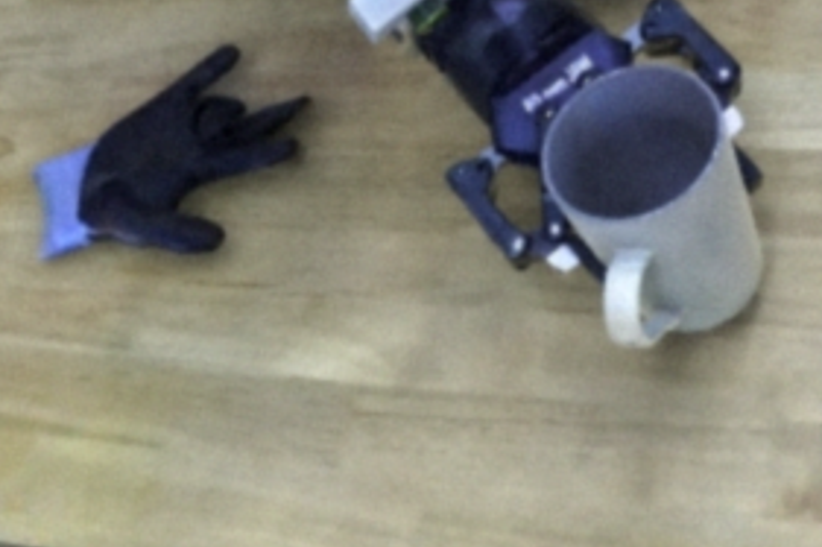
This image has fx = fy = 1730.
Query: How far does the black glove near x=174, y=133 sit from the mug near x=688, y=226, in mm?
Result: Roughly 394 mm.
Query: What's the camera depth reading for the mug, in mm?
Result: Roughly 782 mm.
Query: Depth reading at the black glove, in mm?
Result: Roughly 1064 mm.
